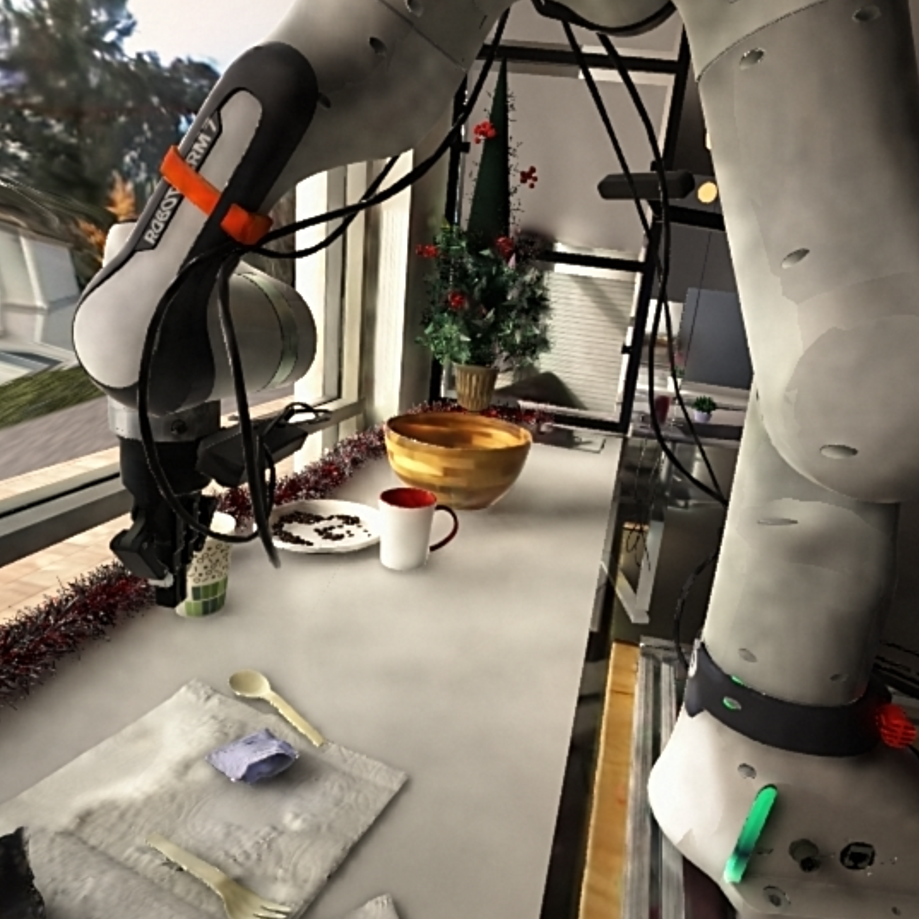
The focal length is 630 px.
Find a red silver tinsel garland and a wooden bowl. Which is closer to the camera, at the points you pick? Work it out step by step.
Red silver tinsel garland: at (33, 634), depth ~ 67.9 cm
Wooden bowl: at (452, 450), depth ~ 115.5 cm
Comparison: 67.9 < 115.5
Answer: red silver tinsel garland
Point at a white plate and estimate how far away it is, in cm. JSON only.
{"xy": [334, 512], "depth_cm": 116.0}
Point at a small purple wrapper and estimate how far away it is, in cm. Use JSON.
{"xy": [249, 747], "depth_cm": 58.4}
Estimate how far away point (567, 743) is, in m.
0.662
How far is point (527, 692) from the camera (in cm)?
73.5
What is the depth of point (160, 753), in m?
0.583
